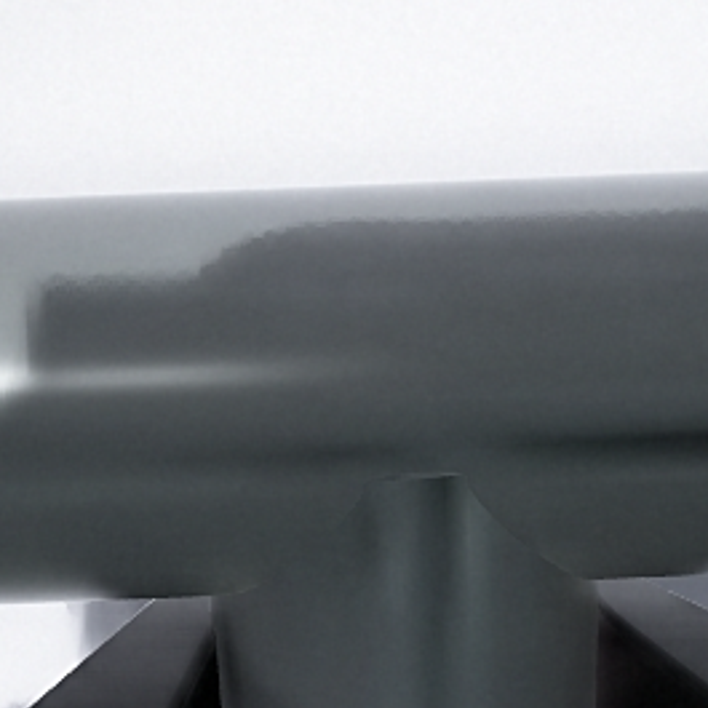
**Question:** Camera-to-surface at [615, 386] range? (in centimeters) Reply in plain English.
**Answer:** Maybe 7.7 centimetres.

**Question:** Estimate the camera's range to the surface at [498, 241]. (in centimeters) Reply in plain English.
**Answer:** Its depth is about 8.0 centimetres.

**Question:** I need the actual distance from the surface at [615, 386] to the surface at [557, 313], not the on-screen one. (in centimeters) Reply in plain English.
**Answer:** I'd say 0.6 centimetres.

**Question:** Range to the surface at [650, 527]? (in centimeters) Reply in plain English.
**Answer:** I'd estimate 8.0 centimetres.

**Question:** Would the surface at [145, 669] be more than 20 centimetres from the camera in this shot? Return a boolean.
**Answer:** false

**Question:** The surface at [236, 637] — depth? (in centimeters) Reply in plain English.
**Answer:** I'd estimate 8.7 centimetres.

**Question:** Give the depth of the surface at [65, 388] relative to the camera. (in centimeters) Reply in plain English.
**Answer:** I'd say 7.5 centimetres.

**Question:** distance from camera to the surface at [557, 313]? (in centimeters) Reply in plain English.
**Answer:** I'd estimate 7.7 centimetres.

